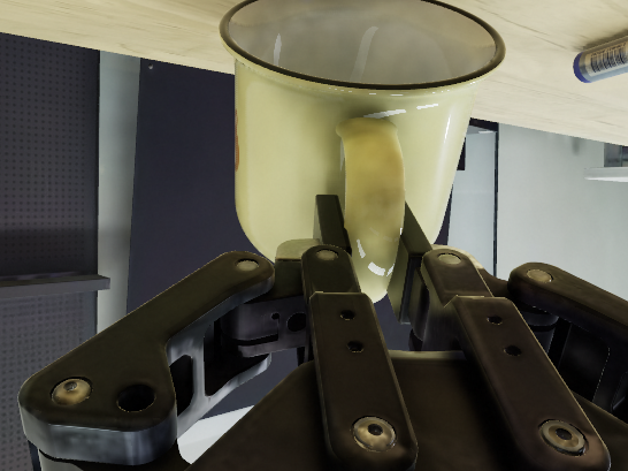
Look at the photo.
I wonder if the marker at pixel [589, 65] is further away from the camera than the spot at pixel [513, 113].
No.

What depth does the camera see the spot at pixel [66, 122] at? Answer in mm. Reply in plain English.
810mm.

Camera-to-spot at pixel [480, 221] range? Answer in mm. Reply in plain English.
Approximately 1598mm.

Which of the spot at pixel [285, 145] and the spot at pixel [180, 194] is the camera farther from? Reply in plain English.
The spot at pixel [180, 194] is further.

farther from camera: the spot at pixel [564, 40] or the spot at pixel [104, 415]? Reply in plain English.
The spot at pixel [564, 40] is farther.

